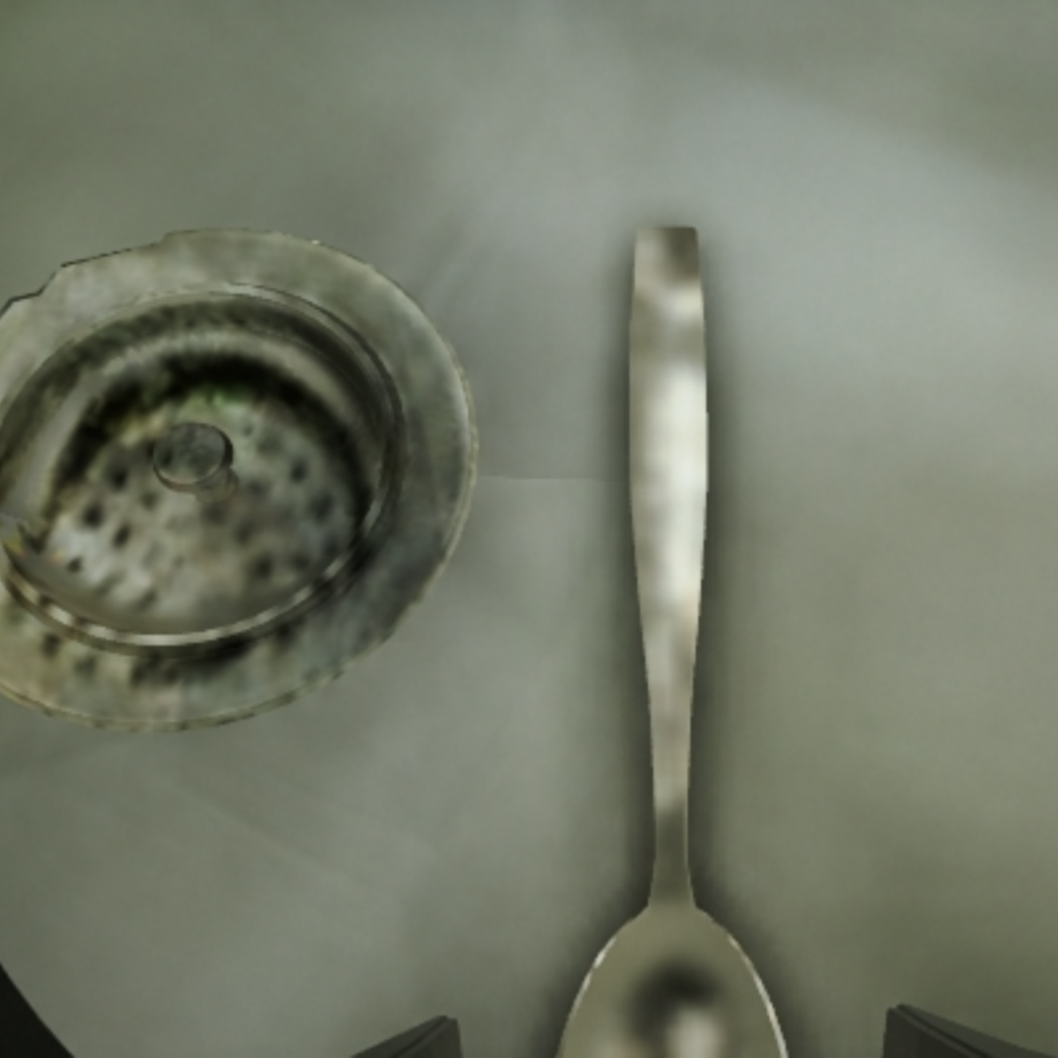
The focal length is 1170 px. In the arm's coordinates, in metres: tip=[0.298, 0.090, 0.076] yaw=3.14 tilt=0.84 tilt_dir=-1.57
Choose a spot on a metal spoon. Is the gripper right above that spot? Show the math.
Metal spoon: at (691, 964)
Going straight down, the gripper lands at: (667, 1026)
Gap right in the picture ≈ 0.005 m
Gap up in the picture ≈ 0.010 m
Picture right, in the arm's axes = (cos(yaw), sin(yaw)) = (cos(3.14), sin(3.14)) = (-1.000, 0.002)
Picture up, in the arm's axes = (-sin(yaw), cos(yaw)) = (-0.002, -1.000)
Move = gap right × picture right + gap up × picture up = 0.005 × (-1.000, 0.002) + 0.010 × (-0.002, -1.000) = (-0.005, -0.010) m
Goal = tip + move = (0.298, 0.090) + (-0.005, -0.010) = (0.293, 0.080) m
Distance to move = √((-0.005)² + (-0.010)²) = 0.011 m
Lined up (within 0.02 m)? 0.011 < 0.02, so yes
